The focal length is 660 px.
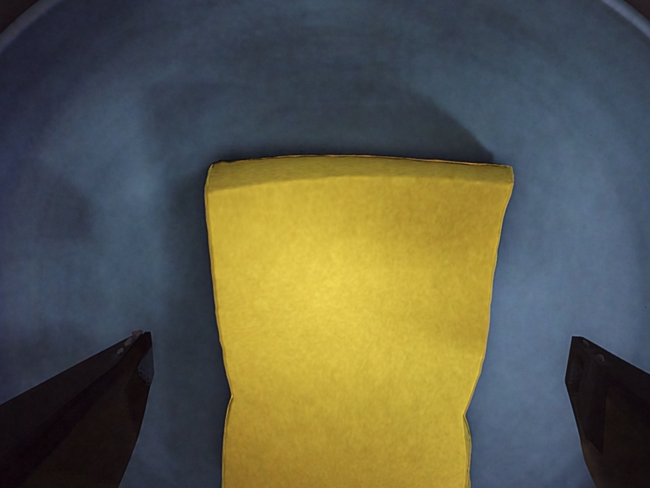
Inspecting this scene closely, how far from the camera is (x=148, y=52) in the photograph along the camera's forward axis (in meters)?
0.143

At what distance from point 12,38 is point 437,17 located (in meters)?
0.083

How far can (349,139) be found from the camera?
0.151 m

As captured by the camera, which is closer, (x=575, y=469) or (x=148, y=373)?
(x=148, y=373)

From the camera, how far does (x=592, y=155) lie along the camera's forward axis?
15.0 cm

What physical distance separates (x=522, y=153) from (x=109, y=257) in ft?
0.338

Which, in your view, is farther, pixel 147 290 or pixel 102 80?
pixel 147 290

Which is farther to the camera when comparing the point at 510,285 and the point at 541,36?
the point at 510,285

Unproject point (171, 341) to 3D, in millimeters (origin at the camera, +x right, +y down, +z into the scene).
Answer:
(-41, 26, 175)

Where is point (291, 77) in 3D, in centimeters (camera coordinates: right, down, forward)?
(-0.7, -3.7, 14.6)

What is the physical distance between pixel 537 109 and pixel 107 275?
0.364 feet

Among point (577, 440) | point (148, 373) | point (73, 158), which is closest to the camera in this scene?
point (148, 373)

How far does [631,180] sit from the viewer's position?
0.493ft

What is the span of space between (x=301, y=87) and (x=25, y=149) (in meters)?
0.064

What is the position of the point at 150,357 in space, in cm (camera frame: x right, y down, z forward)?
(-3.5, 2.3, 13.2)

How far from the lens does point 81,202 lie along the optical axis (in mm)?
160

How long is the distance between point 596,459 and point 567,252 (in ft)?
0.191

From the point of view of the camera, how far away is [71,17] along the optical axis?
0.127 metres

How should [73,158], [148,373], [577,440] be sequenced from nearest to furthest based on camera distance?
[148,373], [73,158], [577,440]

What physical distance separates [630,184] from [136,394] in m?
0.116

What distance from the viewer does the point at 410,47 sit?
0.468 ft

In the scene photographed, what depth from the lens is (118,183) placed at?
0.518 ft

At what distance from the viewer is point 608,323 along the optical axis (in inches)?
6.61
